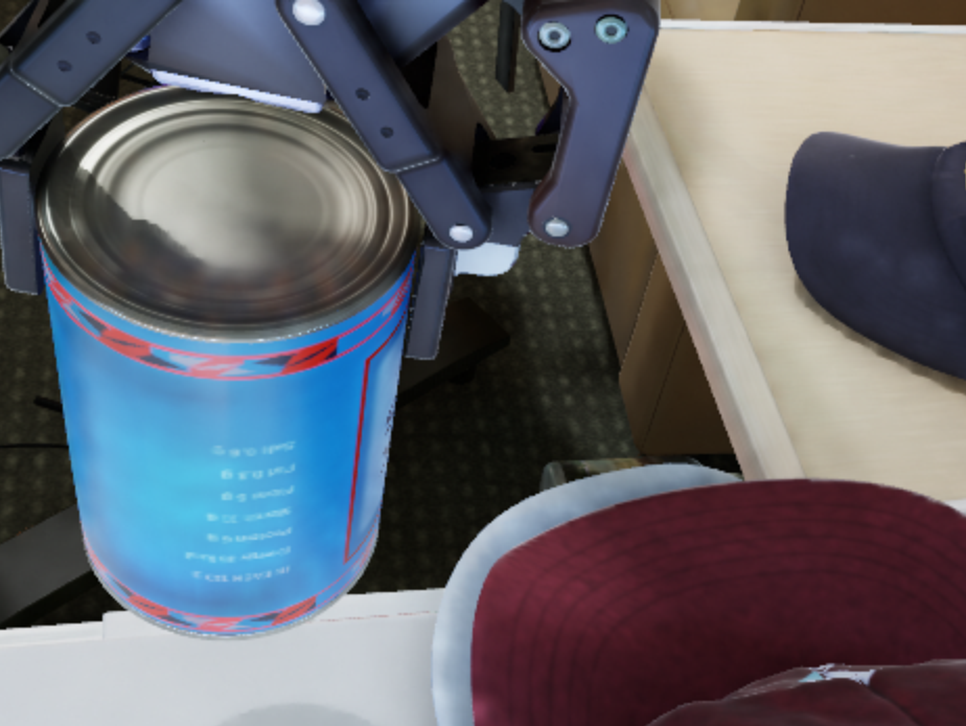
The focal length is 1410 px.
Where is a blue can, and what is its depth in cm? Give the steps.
Position in the image: (180, 404)
Endpoints: (54, 343), (397, 391)
Size in the image = √((397 − 54)² + (391 − 343)²) = 346 px
True size ≈ 7.0 cm
Distance from the camera = focal length × true size ÷ size in the image = 1410 × 7.0 ÷ 346 = 28.5 cm
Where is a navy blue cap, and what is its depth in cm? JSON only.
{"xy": [904, 266], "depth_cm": 67.2}
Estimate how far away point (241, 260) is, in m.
0.276
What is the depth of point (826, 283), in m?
0.672
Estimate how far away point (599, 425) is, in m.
1.514
